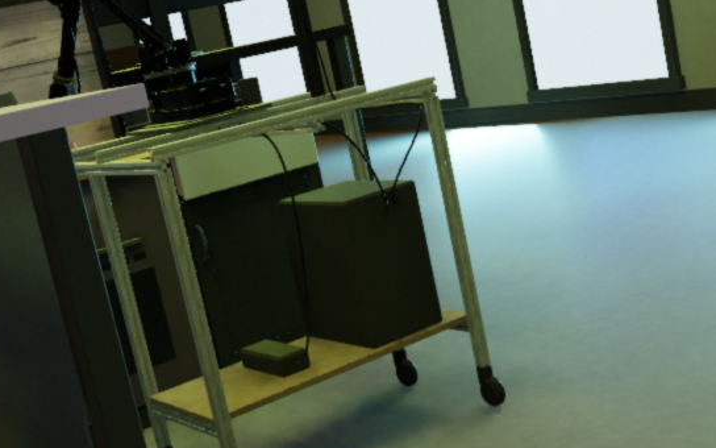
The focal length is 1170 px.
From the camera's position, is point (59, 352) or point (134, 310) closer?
point (59, 352)

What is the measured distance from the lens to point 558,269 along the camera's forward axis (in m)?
2.98

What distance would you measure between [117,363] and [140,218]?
3.908ft

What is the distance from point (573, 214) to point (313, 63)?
1.70 meters

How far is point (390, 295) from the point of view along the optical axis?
2005 millimetres

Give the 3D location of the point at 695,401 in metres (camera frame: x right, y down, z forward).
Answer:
(0.560, 0.293, 1.922)

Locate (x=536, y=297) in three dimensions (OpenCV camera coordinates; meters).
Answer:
(0.424, 0.174, 2.766)

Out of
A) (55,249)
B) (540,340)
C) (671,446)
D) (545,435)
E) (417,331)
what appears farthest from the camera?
(540,340)

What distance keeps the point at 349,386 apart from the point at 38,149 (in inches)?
52.27

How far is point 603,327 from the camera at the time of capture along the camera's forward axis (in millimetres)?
2422

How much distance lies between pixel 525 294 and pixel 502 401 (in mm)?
755

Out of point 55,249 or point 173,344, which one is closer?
point 55,249

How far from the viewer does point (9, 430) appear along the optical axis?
202.9cm

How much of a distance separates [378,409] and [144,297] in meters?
0.54

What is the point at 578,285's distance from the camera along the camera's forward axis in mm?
2790

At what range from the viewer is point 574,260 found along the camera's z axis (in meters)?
3.04

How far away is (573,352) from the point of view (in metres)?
2.30

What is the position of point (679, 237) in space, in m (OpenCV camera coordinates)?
(0.843, 0.036, 3.040)

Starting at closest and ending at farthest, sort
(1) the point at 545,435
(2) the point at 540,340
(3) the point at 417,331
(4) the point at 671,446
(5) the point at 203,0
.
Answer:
(4) the point at 671,446, (1) the point at 545,435, (3) the point at 417,331, (2) the point at 540,340, (5) the point at 203,0

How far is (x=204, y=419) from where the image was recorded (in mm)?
1836

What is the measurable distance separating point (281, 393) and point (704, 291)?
3.585ft

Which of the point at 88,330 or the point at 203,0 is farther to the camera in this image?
the point at 203,0

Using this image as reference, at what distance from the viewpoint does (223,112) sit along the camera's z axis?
202.7 centimetres
